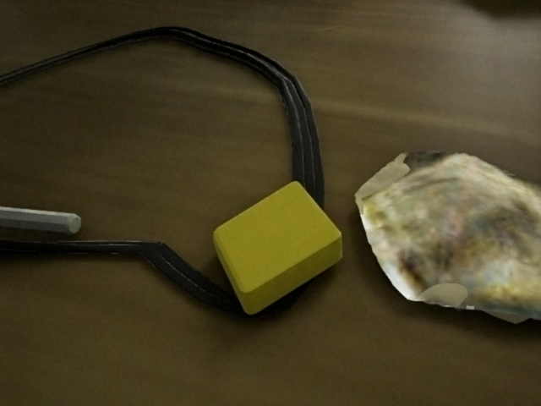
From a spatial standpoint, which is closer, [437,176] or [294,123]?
[437,176]

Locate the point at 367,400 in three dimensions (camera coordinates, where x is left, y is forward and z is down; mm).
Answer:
(-24, 111, 48)

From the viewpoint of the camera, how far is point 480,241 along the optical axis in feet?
0.453

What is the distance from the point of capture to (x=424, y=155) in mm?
176

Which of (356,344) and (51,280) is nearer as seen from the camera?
(356,344)

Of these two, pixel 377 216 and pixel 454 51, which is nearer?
pixel 377 216

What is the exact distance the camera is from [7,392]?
116 mm

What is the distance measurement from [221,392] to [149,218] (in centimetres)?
7.3

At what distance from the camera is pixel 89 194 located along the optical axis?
176 mm

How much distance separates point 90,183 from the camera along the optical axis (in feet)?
0.596

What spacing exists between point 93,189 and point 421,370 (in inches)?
5.32

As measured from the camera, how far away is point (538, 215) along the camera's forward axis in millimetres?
147

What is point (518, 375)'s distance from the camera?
0.114 metres

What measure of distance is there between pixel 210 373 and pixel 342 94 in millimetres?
158

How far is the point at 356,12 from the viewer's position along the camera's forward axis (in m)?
0.319

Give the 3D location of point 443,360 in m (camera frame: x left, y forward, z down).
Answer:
(-0.045, 0.117, 0.041)

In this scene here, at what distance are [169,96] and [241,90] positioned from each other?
0.038 m
